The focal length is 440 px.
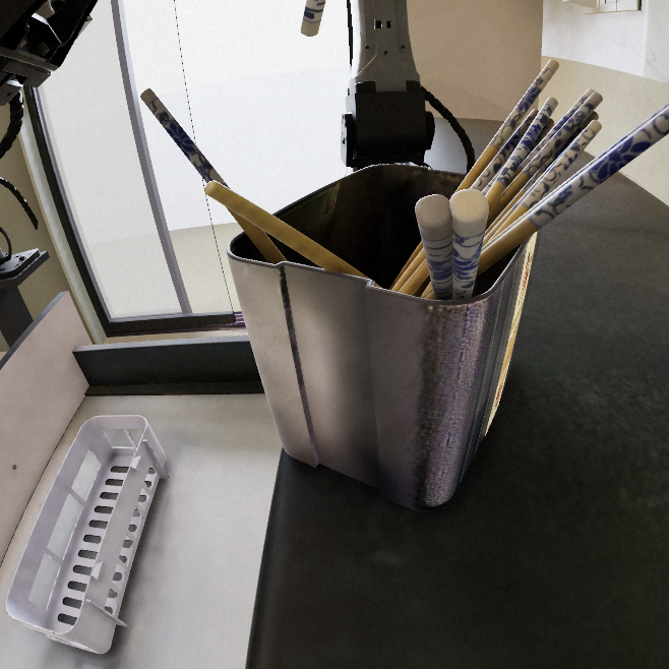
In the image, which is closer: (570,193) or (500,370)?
(570,193)

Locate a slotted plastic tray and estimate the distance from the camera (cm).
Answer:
(82,633), 26.5 cm

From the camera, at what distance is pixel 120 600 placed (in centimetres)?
33.3

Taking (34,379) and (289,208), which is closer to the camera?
(289,208)

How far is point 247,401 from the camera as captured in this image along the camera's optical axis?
1.844 feet

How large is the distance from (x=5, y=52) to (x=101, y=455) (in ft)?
1.578

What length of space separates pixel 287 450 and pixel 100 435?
1.189 ft

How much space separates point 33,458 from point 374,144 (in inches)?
22.17

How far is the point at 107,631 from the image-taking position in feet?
0.975

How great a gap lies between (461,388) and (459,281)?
0.165ft

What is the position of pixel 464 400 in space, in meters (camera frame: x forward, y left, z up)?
(0.153, -0.047, -0.024)

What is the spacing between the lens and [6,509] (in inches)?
16.02

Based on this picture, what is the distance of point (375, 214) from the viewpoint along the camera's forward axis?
0.911 feet

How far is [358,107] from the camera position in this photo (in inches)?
14.29

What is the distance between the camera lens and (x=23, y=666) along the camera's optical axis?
27.3 centimetres

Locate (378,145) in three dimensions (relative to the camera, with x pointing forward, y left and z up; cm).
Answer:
(38.7, -3.9, 18.0)

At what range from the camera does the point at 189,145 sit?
172 mm

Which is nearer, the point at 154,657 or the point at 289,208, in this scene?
the point at 289,208
